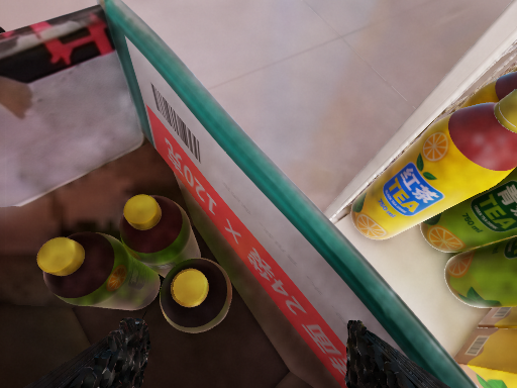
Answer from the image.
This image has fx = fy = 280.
- The yellow bottle near <458, 157> or point <126, 287>: which one is nearer the fingertips?
= yellow bottle near <458, 157>
- Point <415, 161> or point <169, 382>: which one is nearer the fingertips?
= point <415, 161>
